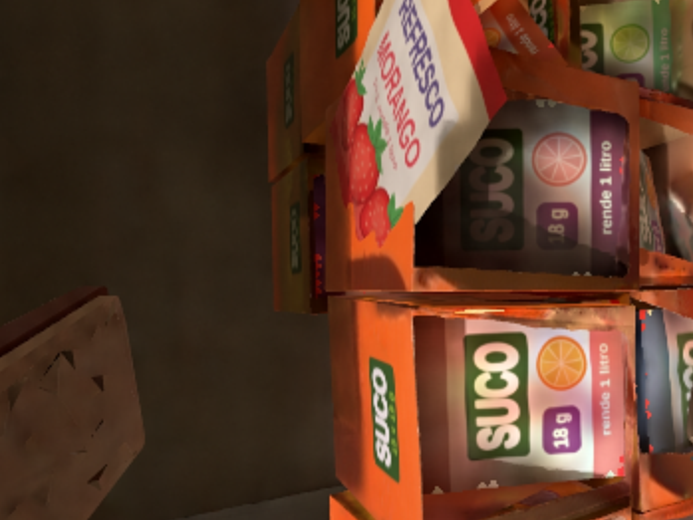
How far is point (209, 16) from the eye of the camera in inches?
18.54

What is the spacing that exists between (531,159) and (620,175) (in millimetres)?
39

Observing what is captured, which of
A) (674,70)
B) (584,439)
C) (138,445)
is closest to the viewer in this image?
(138,445)

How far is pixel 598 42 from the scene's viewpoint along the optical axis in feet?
1.021

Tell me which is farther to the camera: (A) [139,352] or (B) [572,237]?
(A) [139,352]

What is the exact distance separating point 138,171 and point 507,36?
0.982ft

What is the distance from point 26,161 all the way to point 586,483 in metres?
0.420

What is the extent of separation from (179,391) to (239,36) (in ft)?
0.975

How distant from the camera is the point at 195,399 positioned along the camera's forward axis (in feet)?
1.462

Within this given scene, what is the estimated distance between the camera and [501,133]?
8.95 inches

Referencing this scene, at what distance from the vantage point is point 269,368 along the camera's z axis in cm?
46.6

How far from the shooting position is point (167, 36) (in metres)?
0.459

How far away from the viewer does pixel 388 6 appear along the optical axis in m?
0.193

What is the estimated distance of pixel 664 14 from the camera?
0.302 m

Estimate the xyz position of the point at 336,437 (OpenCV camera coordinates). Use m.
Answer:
(-0.003, 0.086, 0.260)

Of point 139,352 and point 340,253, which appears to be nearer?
point 340,253

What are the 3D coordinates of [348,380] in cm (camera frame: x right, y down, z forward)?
(0.2, 5.4, 24.0)
